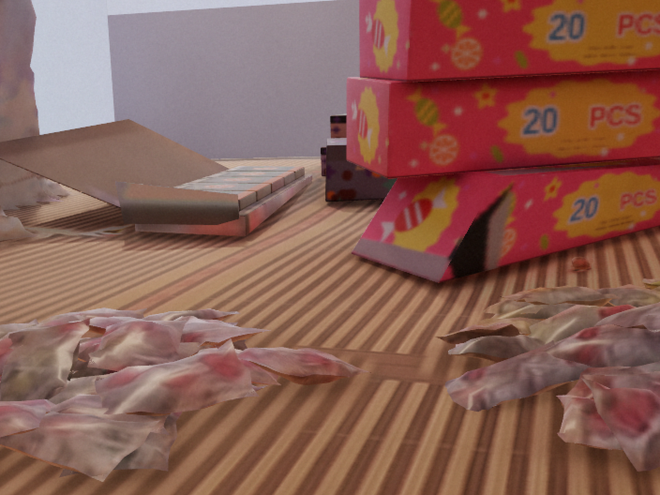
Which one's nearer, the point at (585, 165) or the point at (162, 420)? The point at (162, 420).
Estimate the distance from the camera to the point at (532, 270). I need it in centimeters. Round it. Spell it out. Forty-two centimetres.
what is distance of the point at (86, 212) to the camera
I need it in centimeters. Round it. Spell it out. Sixty-six centimetres.
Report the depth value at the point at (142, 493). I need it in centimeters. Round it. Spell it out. Twenty centimetres.
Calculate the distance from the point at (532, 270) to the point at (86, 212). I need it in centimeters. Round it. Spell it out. Thirty-eight centimetres.
